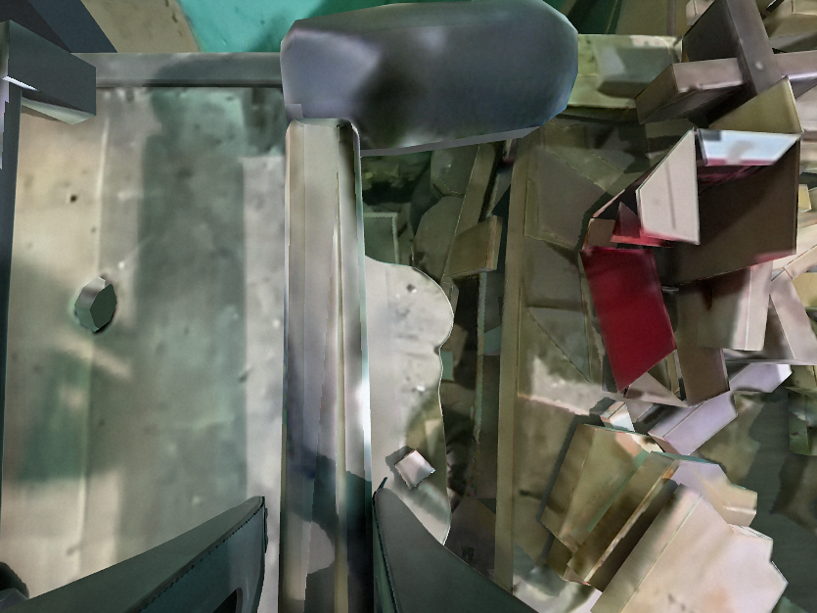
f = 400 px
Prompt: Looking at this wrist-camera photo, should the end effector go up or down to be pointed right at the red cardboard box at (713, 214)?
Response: Up in the wrist-cam view.

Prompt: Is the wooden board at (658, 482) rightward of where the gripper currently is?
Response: yes

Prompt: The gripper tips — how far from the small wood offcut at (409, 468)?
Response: Around 182 mm, I'd say.

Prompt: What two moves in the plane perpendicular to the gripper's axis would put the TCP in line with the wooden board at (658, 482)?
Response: The alignment correction needed for the wooden board at (658, 482) in the end effector's frame is 150 mm to the right and 52 mm down.

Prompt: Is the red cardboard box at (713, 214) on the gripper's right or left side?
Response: Right!

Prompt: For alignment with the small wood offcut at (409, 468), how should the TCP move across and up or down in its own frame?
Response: Go 35 mm to the right and 81 mm down.

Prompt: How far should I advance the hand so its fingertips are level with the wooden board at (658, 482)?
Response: About 98 mm, forward only.

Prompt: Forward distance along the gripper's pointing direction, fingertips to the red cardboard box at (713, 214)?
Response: Approximately 153 mm.

